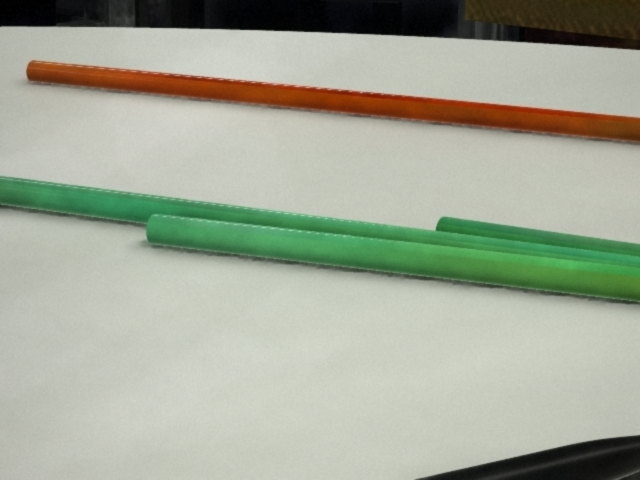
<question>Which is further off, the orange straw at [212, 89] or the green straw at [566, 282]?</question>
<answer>the orange straw</answer>
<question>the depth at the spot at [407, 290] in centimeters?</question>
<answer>53.4 cm</answer>
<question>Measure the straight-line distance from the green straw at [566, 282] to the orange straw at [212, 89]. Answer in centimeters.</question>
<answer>27.5 cm</answer>
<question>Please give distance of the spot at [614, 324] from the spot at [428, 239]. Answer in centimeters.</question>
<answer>6.8 cm</answer>
